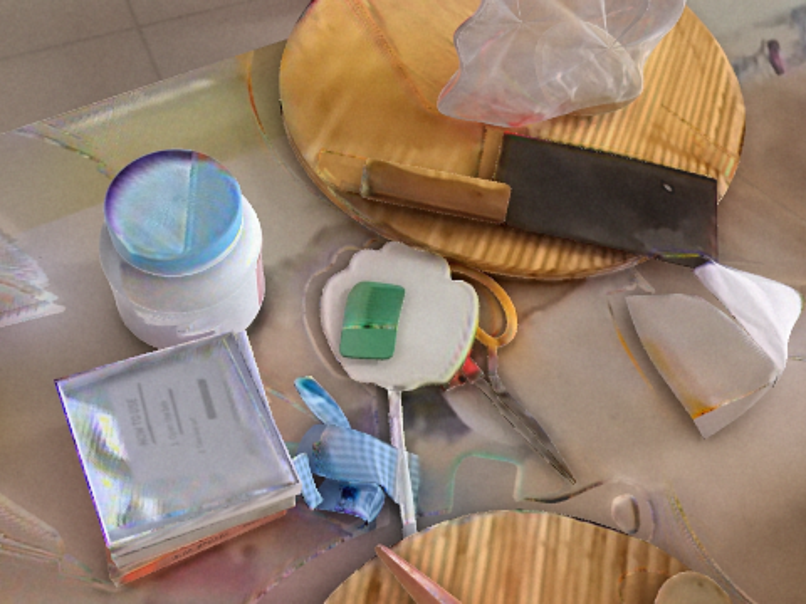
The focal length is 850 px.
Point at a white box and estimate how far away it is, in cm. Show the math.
Location: (188, 450)
Opposite edges: (82, 469), (268, 407)
Apparent span = √((268 - 82)² + (469 - 407)²) = 196 px
True span ≈ 12.6 cm
Depth = focal length × true span / apparent span = 850 × 12.6 / 196 = 54.6 cm
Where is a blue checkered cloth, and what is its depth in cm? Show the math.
Location: (338, 443)
Opposite edges: (309, 508), (365, 433)
Apparent span = √((365 - 309)² + (508 - 433)²) = 94 px
True span ≈ 6.7 cm
Depth = focal length × true span / apparent span = 850 × 6.7 / 94 = 60.6 cm
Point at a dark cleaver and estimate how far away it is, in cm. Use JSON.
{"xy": [586, 188], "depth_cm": 73.0}
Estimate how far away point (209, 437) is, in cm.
56.1
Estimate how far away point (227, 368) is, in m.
0.58
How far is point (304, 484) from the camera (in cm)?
57.4
